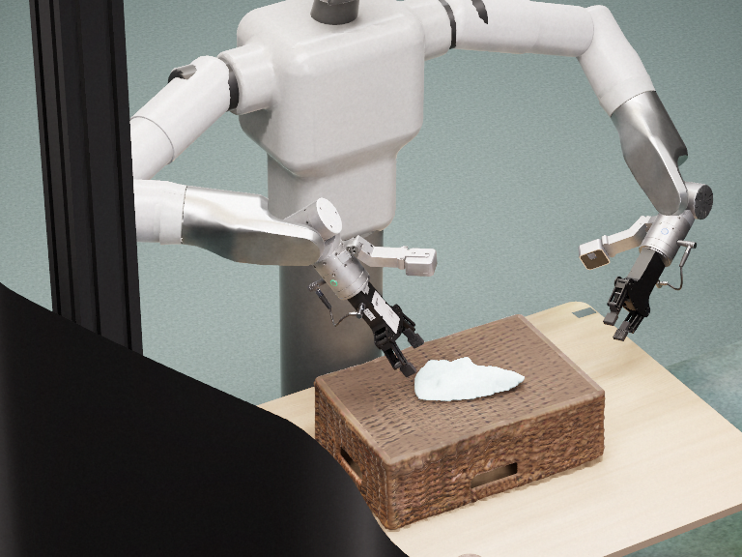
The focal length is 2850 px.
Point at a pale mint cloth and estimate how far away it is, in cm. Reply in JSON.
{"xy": [448, 375], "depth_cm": 436.0}
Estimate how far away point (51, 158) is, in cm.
249.0
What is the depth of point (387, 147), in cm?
446.0
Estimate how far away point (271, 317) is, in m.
5.872
